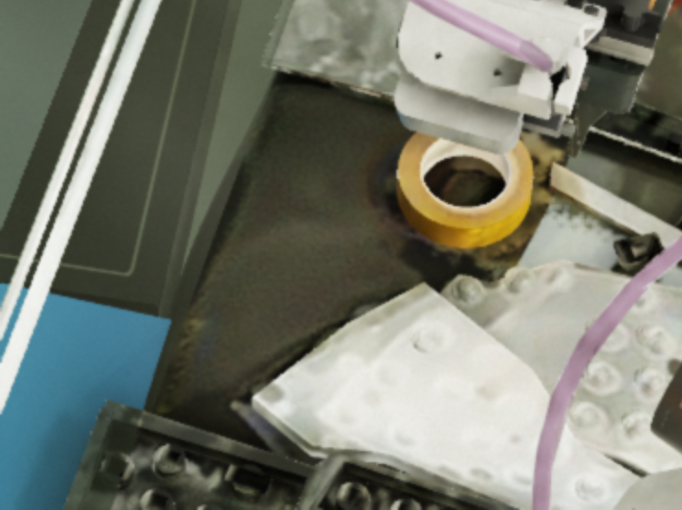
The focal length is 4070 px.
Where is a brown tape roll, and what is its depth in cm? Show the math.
Pixel: (515, 164)
Edges: (396, 188), (530, 195)
Apparent span = sqrt((530 - 396)**2 + (195 - 188)**2) = 134 px
Real span ~ 5.1 cm
Distance from the camera = focal length * real span / apparent span = 4070 * 5.1 / 134 = 154.9 cm
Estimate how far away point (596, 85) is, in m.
1.380
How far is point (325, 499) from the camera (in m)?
1.462
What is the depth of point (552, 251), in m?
1.532
